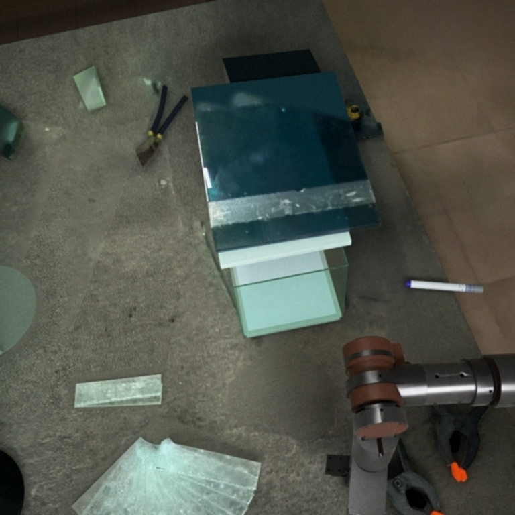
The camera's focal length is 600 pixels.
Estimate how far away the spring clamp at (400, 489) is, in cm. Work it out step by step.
True size ≈ 5.7 cm
Endpoints: (388, 498), (420, 476)
Size in pixels = √((420 - 388)² + (498 - 476)²) = 39 px
Distance from the camera = focal length · true size / size in pixels = 600 · 5.7 / 39 = 87.7 cm
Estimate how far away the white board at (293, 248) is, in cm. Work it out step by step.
True size ≈ 20.0 cm
Endpoints: (219, 261), (350, 239)
Size in pixels = √((350 - 219)² + (261 - 239)²) = 133 px
Distance from the camera = focal length · true size / size in pixels = 600 · 20.0 / 133 = 90.2 cm
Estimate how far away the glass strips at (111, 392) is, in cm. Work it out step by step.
True size ≈ 14.6 cm
Endpoints: (75, 395), (162, 389)
Size in pixels = √((162 - 75)² + (395 - 389)²) = 87 px
Distance from the camera = focal length · true size / size in pixels = 600 · 14.6 / 87 = 100.7 cm
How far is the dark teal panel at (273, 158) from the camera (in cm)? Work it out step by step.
True size ≈ 25.8 cm
Endpoints: (202, 170), (358, 145)
Size in pixels = √((358 - 202)² + (170 - 145)²) = 158 px
Distance from the camera = focal length · true size / size in pixels = 600 · 25.8 / 158 = 98.0 cm
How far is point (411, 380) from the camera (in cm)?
63.7
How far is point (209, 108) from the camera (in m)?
1.05
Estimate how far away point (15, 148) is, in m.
1.30
